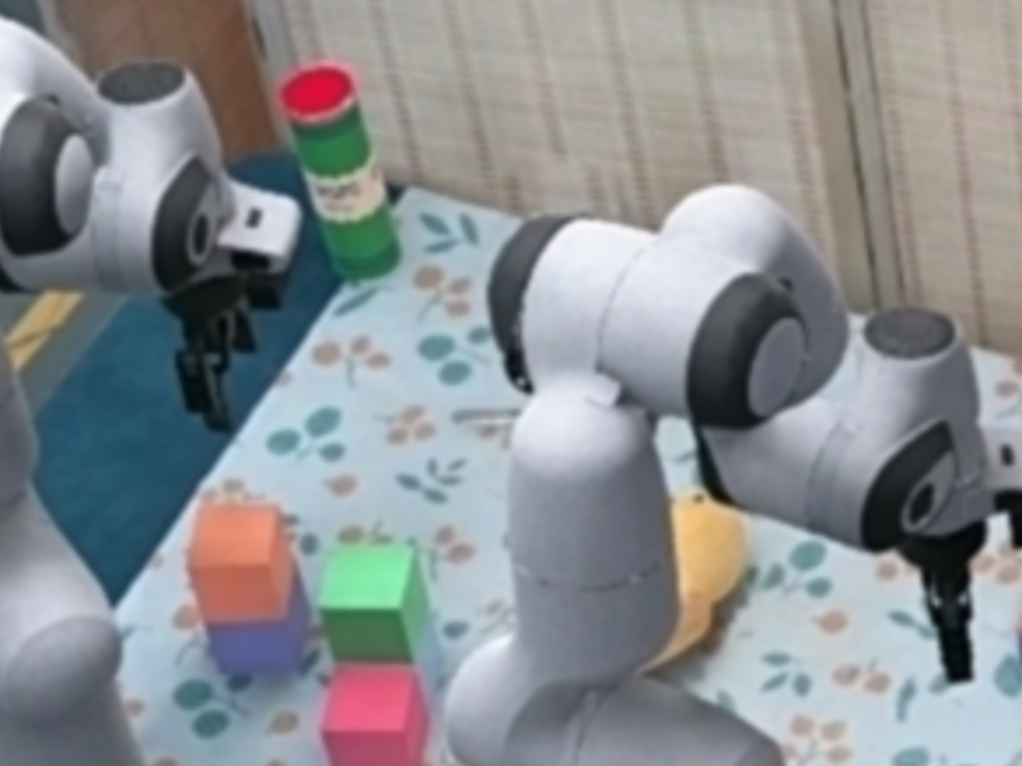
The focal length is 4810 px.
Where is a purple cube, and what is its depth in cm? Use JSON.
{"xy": [271, 634], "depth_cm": 407.9}
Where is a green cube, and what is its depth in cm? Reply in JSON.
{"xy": [376, 578], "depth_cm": 398.6}
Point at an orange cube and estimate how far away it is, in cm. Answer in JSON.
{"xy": [222, 578], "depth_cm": 402.4}
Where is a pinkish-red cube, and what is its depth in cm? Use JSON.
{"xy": [397, 725], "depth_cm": 397.4}
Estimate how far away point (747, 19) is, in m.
4.530
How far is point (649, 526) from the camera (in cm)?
313.2
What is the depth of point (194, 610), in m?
4.174
